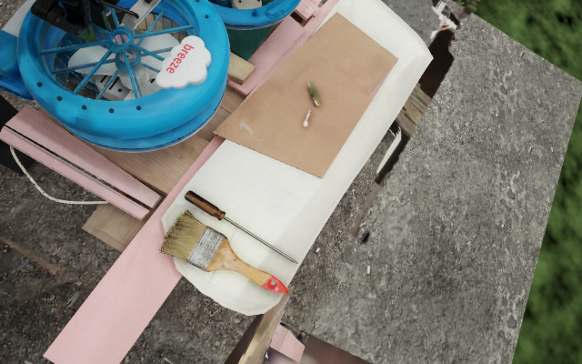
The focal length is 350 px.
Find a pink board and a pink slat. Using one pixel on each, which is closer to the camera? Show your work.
Pink board: at (289, 26), depth ≈ 78.3 cm
Pink slat: at (52, 132), depth ≈ 58.0 cm
Depths: 58.0 < 78.3
Closer: pink slat
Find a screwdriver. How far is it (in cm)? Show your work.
Position in the image: (205, 203)
Edges: (185, 193), (298, 263)
Apparent size = √((298 - 185)² + (263 - 193)²) = 133 px
Physical size ≈ 22.6 cm
Distance = focal length · physical size / apparent size = 350 · 22.6 / 133 = 59.5 cm
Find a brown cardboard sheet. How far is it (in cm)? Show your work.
Position in the image: (266, 122)
Edges: (274, 72), (351, 131)
Apparent size = √((351 - 274)² + (131 - 72)²) = 97 px
Physical size ≈ 20.0 cm
Distance = focal length · physical size / apparent size = 350 · 20.0 / 97 = 72.2 cm
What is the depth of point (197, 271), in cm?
58.8
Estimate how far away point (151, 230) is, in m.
0.60
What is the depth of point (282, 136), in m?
0.67
